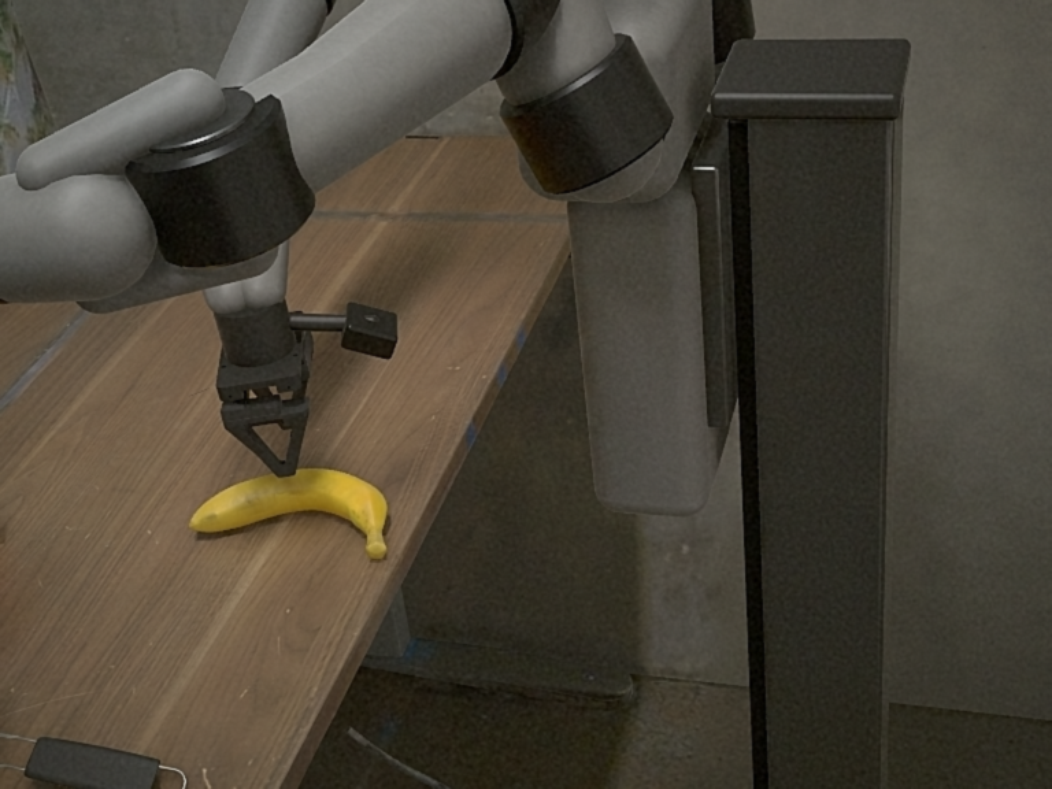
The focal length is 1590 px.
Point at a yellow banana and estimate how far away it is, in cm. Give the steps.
Pixel: (229, 512)
Edges: (218, 493), (384, 519)
Size in pixels = sqrt((384 - 218)^2 + (519 - 493)^2) = 168 px
Real size: about 14.2 cm
Distance = focal length * real size / size in pixels = 1590 * 14.2 / 168 = 134.4 cm
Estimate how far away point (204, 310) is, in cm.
166.1
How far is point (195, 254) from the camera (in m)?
0.808
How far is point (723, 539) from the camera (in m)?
2.204
